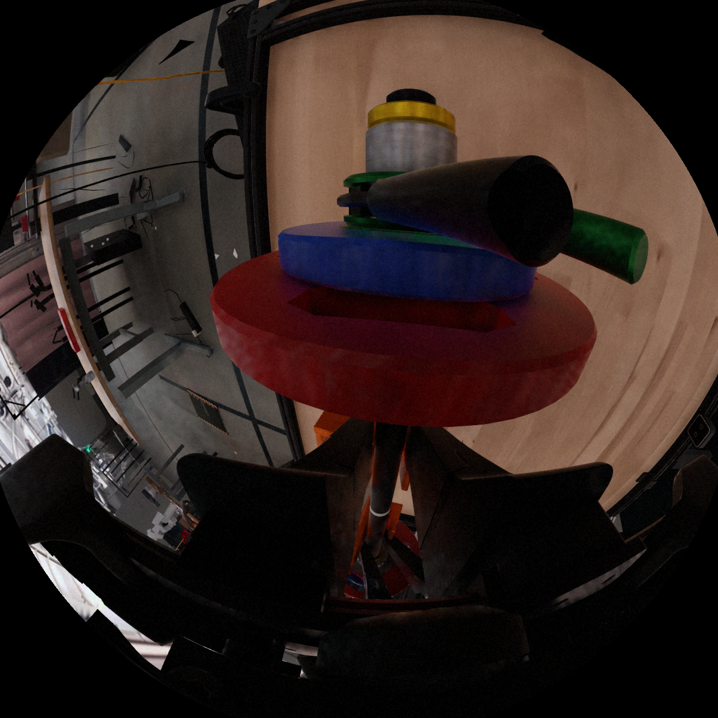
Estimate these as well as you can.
please estimate depth for the clip at (393, 109)
(Unit: millimeters) Format: JSON -> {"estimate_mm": 36}
please estimate depth for pixel (180, 225)
(Unit: millimeters) Format: JSON -> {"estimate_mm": 1313}
please estimate depth for the collar at (473, 192)
(Unit: millimeters) Format: JSON -> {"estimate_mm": 14}
please estimate depth for pixel (252, 389)
(Unit: millimeters) Format: JSON -> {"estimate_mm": 1908}
please estimate depth for pixel (249, 378)
(Unit: millimeters) Format: JSON -> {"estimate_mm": 1851}
please estimate depth for pixel (410, 629)
(Unit: millimeters) Format: JSON -> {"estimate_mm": 13}
